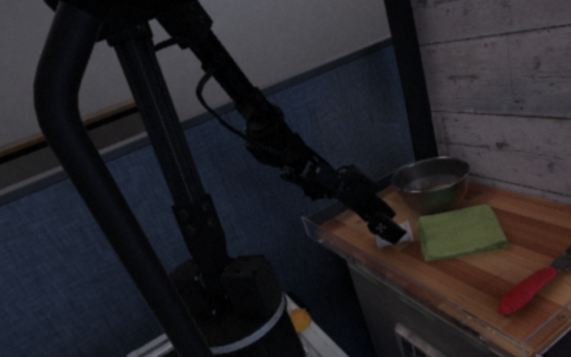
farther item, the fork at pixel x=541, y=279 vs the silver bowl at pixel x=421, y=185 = silver bowl
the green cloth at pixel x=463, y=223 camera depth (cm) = 54.5
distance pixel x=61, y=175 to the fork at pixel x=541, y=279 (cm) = 60.8
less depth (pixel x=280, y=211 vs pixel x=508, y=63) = pixel x=508, y=63
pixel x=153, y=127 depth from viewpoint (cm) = 33.6
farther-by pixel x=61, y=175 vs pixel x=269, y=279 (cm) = 23.4
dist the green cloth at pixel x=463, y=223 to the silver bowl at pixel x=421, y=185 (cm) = 14.9
